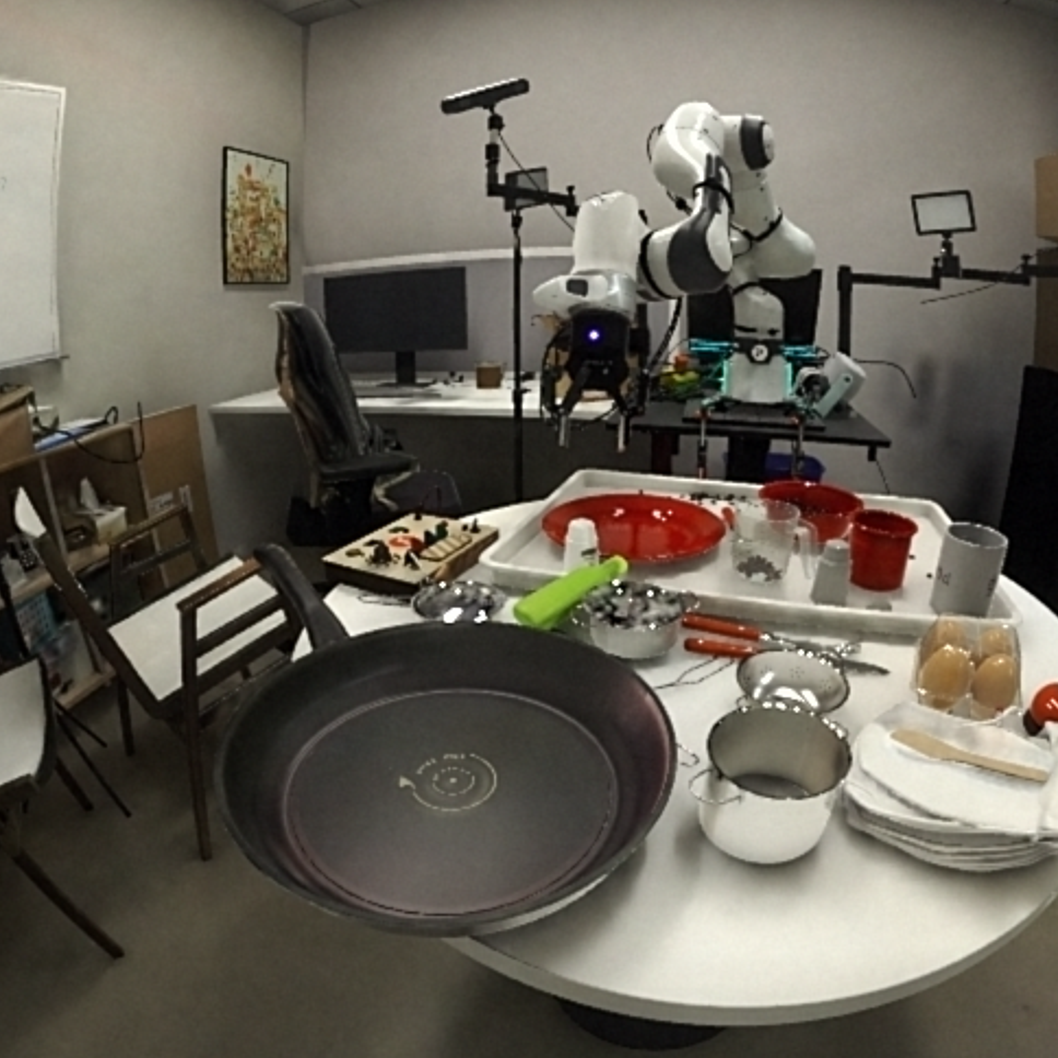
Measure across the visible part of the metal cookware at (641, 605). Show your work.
True size ≈ 9.8 cm
Endpoints: (583, 605), (682, 605)
Size in pixels = 682 − 583 = 99 px
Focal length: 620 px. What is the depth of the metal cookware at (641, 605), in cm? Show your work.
Distance = focal length × true size ÷ size in pixels = 620 × 9.8 ÷ 99 = 61.4 cm
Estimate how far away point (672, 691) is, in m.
0.518
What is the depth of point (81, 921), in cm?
67.1
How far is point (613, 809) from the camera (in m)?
0.379
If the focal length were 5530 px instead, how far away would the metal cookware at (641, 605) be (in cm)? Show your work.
Distance = focal length × true size ÷ size in pixels = 5530 × 9.8 ÷ 99 = 547.4 cm
